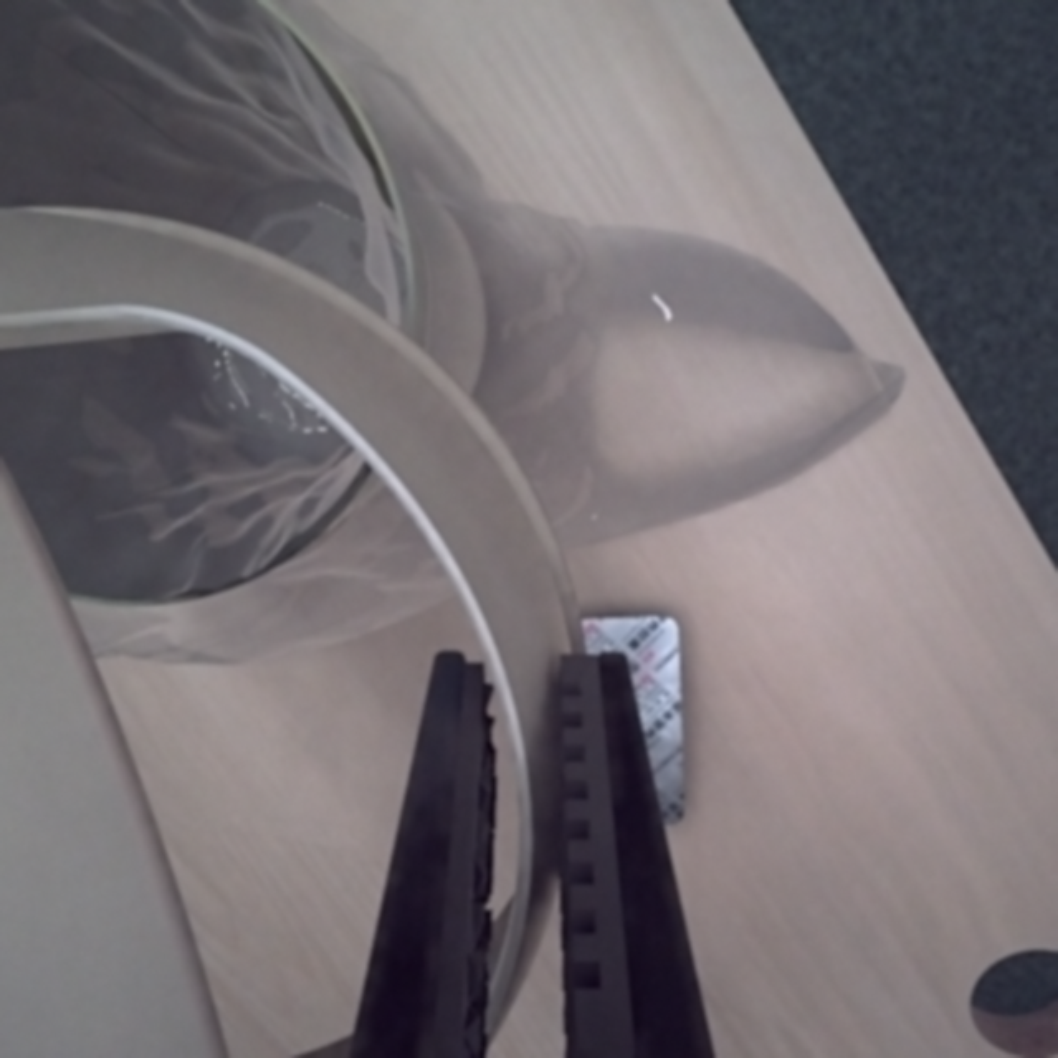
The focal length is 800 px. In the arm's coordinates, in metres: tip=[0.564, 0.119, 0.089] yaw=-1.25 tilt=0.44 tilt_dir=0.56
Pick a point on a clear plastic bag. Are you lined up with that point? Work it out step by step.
Clear plastic bag: at (539, 349)
Where the gripper would land: (585, 492)
Offset right in the image ≈ -0.012 m
Offset up in the image ≈ 0.044 m
Image right, in the arm's axes = (cos(yaw), sin(yaw)) = (cos(-1.25), sin(-1.25)) = (0.315, -0.949)
Image up, in the arm's axes = (-sin(yaw), cos(yaw)) = (0.949, 0.315)
Move = offset right * image right + offset up * image up = -0.012 * (0.315, -0.949) + 0.044 * (0.949, 0.315) = (0.038, 0.025) m
Target = tip + move = (0.564, 0.119) + (0.038, 0.025) = (0.602, 0.144) m
Length of the move = sqrt(0.038^2 + 0.025^2) = 0.045 m
Lined up (within 0.02 m)? 0.045 >= 0.02, so no
